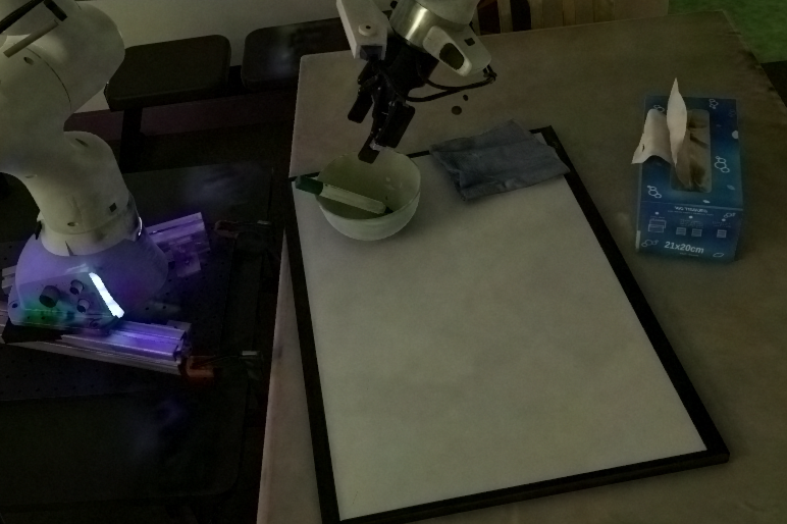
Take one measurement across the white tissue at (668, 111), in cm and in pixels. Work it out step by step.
Physical span: about 10.3 cm
Endpoints: (657, 155), (676, 81)
Span in pixels = sqrt((676 - 657)^2 + (155 - 81)^2) = 76 px
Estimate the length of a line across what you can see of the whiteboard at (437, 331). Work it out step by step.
Physical span: about 43.2 cm
Endpoints: (301, 358), (642, 293)
Span in pixels = sqrt((642 - 301)^2 + (358 - 293)^2) = 347 px
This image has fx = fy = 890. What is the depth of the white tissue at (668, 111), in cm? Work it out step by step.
Distance = focal length * physical span / span in pixels = 890 * 10.3 / 76 = 120.6 cm
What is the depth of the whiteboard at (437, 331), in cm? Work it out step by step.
Distance = focal length * physical span / span in pixels = 890 * 43.2 / 347 = 110.8 cm
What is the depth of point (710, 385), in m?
1.009
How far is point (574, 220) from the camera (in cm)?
121.9
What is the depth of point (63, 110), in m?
1.007
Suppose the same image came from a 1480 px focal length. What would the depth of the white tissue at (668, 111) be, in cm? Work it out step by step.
Distance = focal length * physical span / span in pixels = 1480 * 10.3 / 76 = 200.6 cm
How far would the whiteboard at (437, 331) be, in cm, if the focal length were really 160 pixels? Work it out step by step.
Distance = focal length * physical span / span in pixels = 160 * 43.2 / 347 = 19.9 cm
